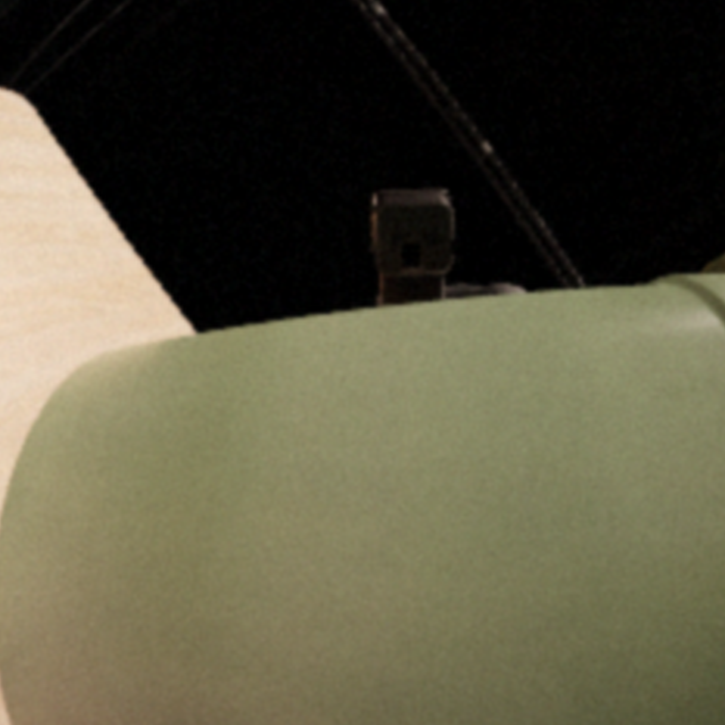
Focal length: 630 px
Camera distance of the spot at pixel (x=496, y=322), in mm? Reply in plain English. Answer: Its depth is about 137 mm.
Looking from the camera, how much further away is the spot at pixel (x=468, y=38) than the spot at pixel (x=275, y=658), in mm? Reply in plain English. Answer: Something like 1130 mm.
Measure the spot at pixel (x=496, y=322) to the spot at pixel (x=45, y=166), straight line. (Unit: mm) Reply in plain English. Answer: Around 506 mm.
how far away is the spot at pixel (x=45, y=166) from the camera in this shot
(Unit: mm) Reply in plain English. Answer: Close to 496 mm.
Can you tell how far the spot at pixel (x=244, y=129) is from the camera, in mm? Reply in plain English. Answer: Close to 1362 mm.
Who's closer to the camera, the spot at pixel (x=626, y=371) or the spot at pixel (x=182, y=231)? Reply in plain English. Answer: Going with the spot at pixel (x=626, y=371).
